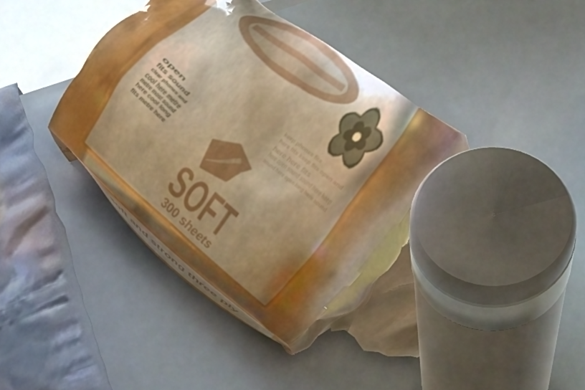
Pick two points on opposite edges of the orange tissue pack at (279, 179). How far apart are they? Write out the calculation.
Physical span ~ 21.6 cm
Edges: (89, 54), (397, 257)
Span in pixels = sqrt((397 - 89)**2 + (257 - 54)**2) = 369 px
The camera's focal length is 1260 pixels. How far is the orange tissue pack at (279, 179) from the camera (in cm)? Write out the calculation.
Depth = focal length * physical span / span in pixels = 1260 * 21.6 / 369 = 73.8 cm
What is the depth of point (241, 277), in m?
0.709
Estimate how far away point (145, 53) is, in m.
0.719
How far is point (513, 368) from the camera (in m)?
0.588
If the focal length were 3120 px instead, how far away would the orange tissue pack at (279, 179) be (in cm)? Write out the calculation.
Depth = focal length * physical span / span in pixels = 3120 * 21.6 / 369 = 182.6 cm
